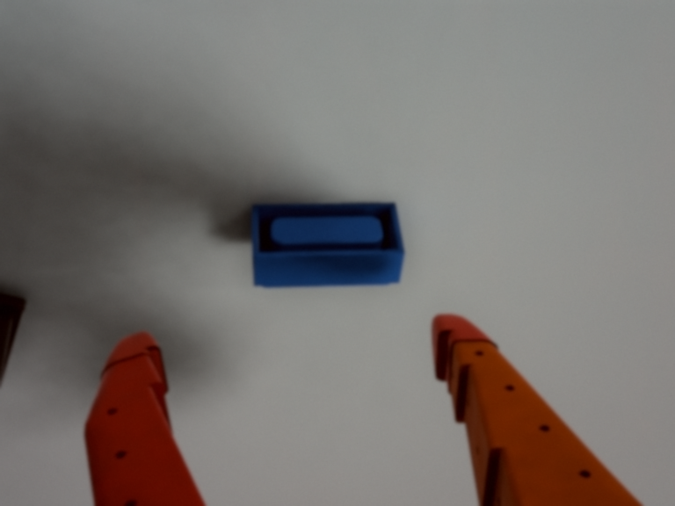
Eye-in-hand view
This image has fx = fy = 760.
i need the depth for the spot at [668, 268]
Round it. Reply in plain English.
0.19 m from the camera.
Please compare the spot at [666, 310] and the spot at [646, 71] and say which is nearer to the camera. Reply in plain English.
I'd say the spot at [646, 71].
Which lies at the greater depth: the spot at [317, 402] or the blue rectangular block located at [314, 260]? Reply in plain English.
It's the spot at [317, 402].
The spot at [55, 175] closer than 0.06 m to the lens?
No.
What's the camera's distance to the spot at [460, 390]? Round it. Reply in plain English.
The camera is 0.13 m from the spot at [460, 390].
